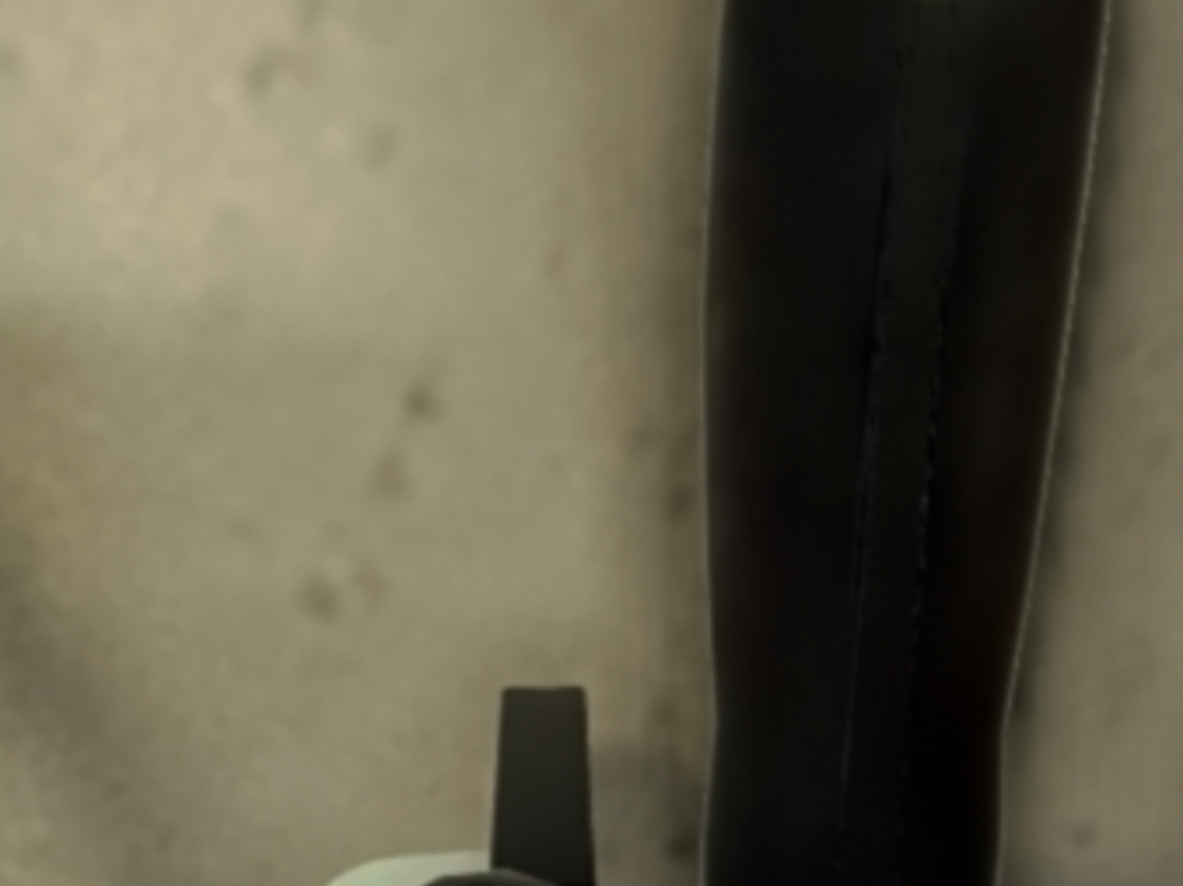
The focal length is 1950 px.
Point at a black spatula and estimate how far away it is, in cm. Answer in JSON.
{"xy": [967, 99], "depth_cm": 15.0}
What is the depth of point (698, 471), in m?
0.180
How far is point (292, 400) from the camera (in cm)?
17.7
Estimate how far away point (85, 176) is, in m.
0.170
